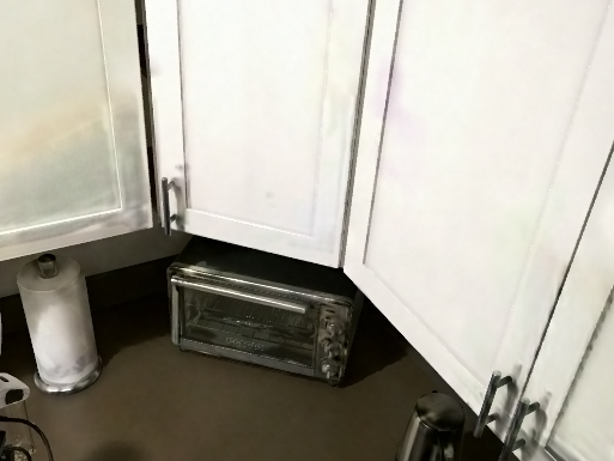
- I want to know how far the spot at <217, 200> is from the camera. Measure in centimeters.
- 126 centimeters
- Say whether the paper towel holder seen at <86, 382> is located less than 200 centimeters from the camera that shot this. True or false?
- true
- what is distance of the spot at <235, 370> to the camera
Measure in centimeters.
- 160 centimeters
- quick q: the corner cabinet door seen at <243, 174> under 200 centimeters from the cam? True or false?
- true
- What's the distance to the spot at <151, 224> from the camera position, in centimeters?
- 132 centimeters
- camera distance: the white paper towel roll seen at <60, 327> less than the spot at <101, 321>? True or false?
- true
